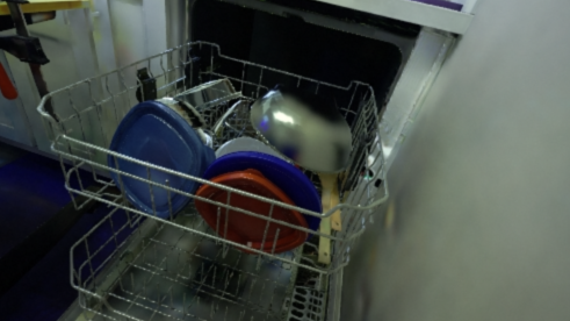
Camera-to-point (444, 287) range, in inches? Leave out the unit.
15.3
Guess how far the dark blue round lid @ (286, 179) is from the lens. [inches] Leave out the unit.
14.7
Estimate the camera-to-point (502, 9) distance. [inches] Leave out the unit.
18.6
